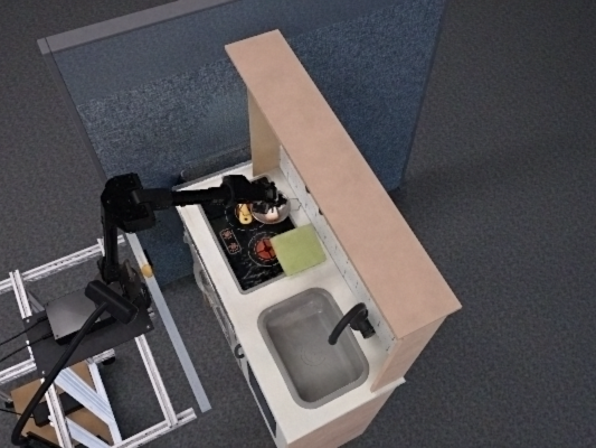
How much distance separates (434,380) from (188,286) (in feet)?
2.97

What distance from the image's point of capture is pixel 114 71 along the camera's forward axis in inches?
50.44

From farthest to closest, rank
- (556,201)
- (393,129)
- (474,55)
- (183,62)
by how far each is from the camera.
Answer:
(474,55) → (556,201) → (393,129) → (183,62)

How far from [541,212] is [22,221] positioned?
1.97 metres

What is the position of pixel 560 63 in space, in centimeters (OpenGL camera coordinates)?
(123.1, 75.2, -267.8)

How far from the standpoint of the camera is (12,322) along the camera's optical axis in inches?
77.97

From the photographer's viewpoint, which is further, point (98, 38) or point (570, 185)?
point (570, 185)

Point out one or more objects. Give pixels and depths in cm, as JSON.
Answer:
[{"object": "green cloth", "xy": [287, 250], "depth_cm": 137.6}]

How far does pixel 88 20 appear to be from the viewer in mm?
2689

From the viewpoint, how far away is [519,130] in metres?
2.47

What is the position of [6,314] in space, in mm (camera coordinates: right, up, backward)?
(-979, -302, -1993)

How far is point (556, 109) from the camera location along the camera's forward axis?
253.7cm

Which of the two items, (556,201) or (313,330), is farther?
(556,201)

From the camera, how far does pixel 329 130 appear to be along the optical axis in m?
1.02

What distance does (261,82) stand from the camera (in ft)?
3.51

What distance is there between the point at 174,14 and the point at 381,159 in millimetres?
1029

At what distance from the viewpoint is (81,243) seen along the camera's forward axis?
6.995 ft

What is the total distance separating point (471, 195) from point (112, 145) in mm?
1430
